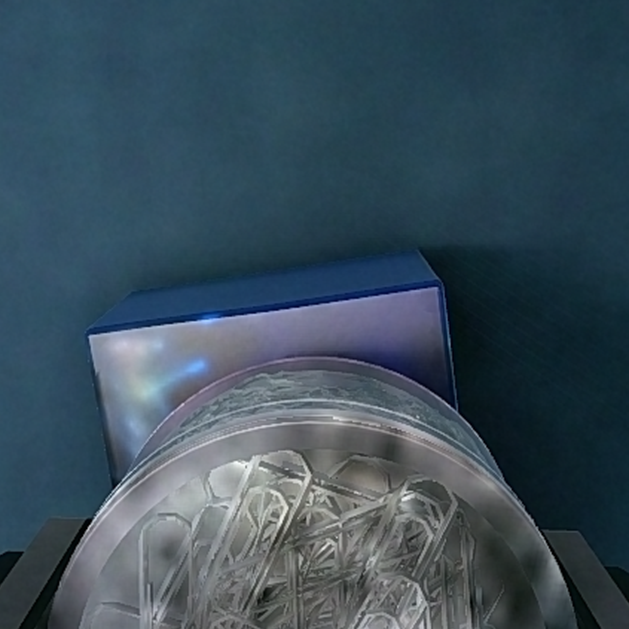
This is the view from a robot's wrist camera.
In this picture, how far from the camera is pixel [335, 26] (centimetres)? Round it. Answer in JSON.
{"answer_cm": 18}
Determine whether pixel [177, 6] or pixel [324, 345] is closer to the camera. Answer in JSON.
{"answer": "pixel [324, 345]"}
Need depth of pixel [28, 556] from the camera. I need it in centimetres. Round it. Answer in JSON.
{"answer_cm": 13}
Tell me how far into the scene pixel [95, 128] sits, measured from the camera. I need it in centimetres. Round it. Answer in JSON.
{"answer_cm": 18}
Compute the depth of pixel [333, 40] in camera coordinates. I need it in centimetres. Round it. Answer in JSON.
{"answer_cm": 18}
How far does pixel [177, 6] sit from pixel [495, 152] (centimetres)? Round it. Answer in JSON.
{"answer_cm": 6}
